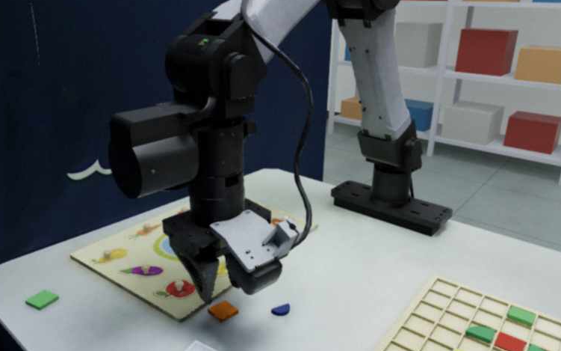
(1) Estimate how far from the lens the purple eggplant puzzle inset at (136, 271) is.
Solution: 23.4 inches.
(2) Say which is nearer to the lens: the spot at (287, 289) or the red square tile at (500, 340).
Solution: The red square tile at (500, 340).
(3) Tell me the distance from the viewpoint to the orange square tile at (222, 309).
Solution: 20.7 inches.
(4) distance the red square tile at (500, 340) and the green square tile at (42, 297)
Solution: 20.5 inches.
